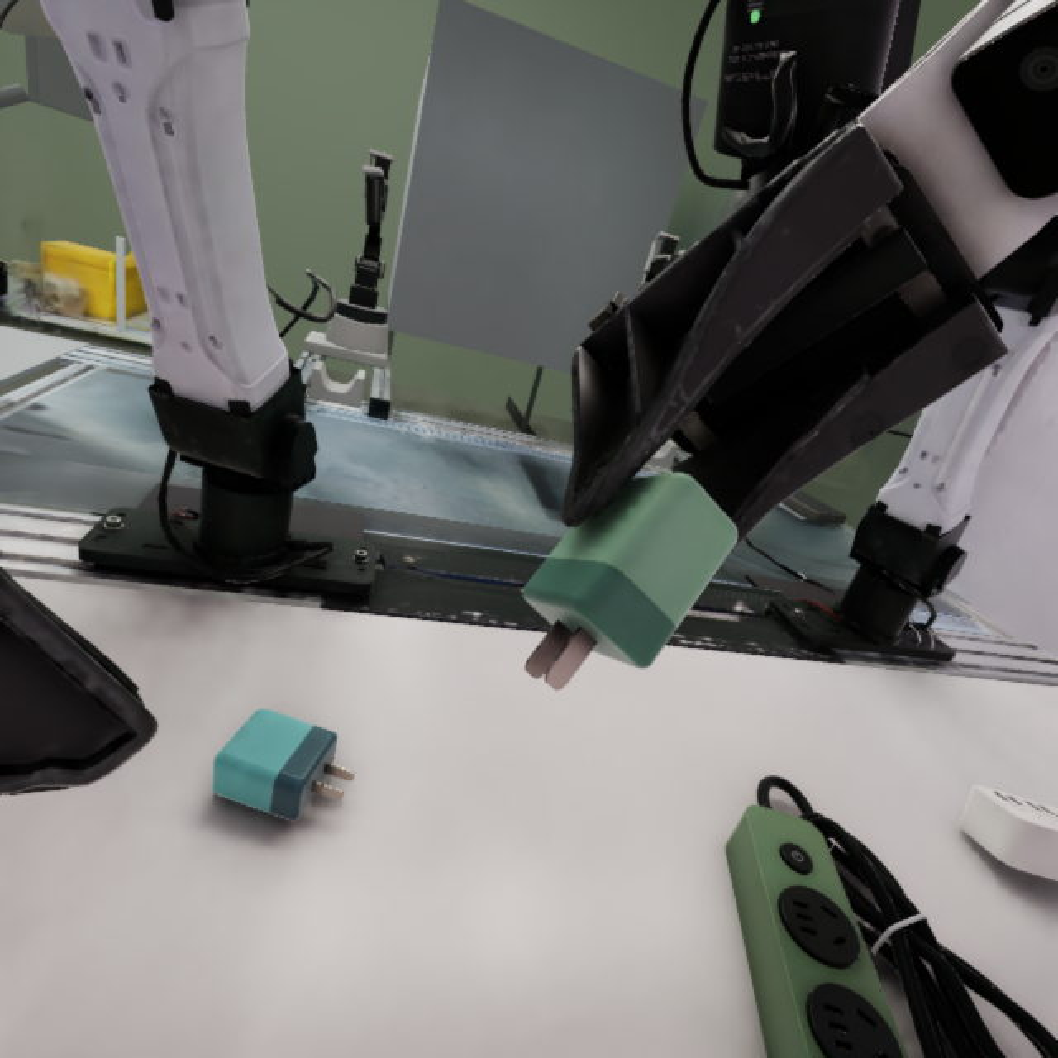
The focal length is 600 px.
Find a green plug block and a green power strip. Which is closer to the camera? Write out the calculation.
Green plug block: at (622, 577), depth: about 13.9 cm
Green power strip: at (807, 1009), depth: about 24.4 cm
Comparison: 13.9 < 24.4
Closer to the camera: green plug block
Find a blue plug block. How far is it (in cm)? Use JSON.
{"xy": [270, 744], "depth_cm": 29.5}
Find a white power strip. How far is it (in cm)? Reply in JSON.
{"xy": [1034, 829], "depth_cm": 36.8}
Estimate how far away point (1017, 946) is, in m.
0.338
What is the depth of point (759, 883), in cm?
29.7
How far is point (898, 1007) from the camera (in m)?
0.287
